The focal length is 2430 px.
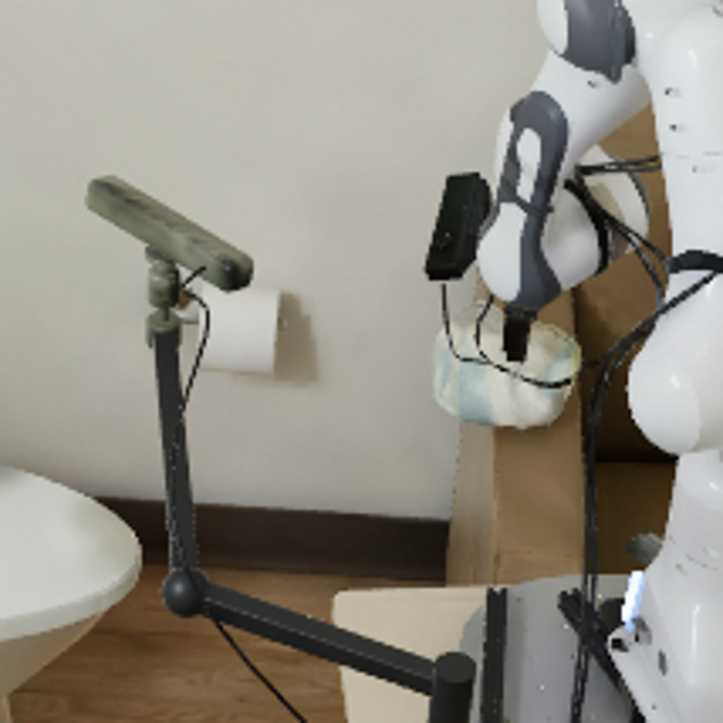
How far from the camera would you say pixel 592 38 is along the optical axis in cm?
200.9

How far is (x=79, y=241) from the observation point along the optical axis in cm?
326.3

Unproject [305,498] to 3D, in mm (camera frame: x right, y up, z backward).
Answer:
(-81, -199, -3527)

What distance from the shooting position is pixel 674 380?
1983 millimetres

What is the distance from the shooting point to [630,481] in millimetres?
3099

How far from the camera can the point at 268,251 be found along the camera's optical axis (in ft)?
10.71

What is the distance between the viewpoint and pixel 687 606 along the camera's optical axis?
216.2cm

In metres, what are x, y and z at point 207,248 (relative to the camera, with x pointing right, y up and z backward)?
(-0.124, 0.091, -1.966)

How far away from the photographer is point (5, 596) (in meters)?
2.93

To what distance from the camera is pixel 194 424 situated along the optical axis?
3.45m

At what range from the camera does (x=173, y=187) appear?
3.21 m

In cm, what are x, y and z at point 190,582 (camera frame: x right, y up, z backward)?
(-12.9, -16.7, -182.5)
